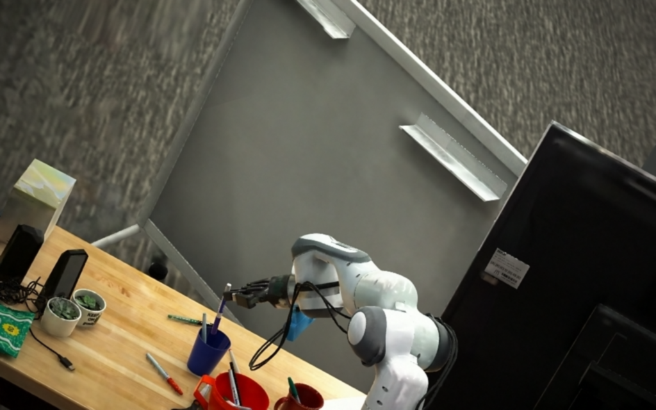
Is the black speaker located at (x=62, y=286) farther from the camera than the surface at (x=178, y=155), or is it the other way around?
Options: the black speaker located at (x=62, y=286) | the surface at (x=178, y=155)
the surface at (x=178, y=155)

I'd like to know the distance between the surface at (x=356, y=360) and the surface at (x=178, y=155).
Options: 0.95 m | 7.01 m | 3.60 m | 1.85 m
0.95 m

Find the distance between the surface at (x=347, y=24) and the camera.
Options: 8.24 m | 5.66 m
5.66 m

Guess how far the surface at (x=464, y=166) is from the lens.
Options: 2.63 m | 1.28 m | 11.11 m | 5.41 m
5.41 m

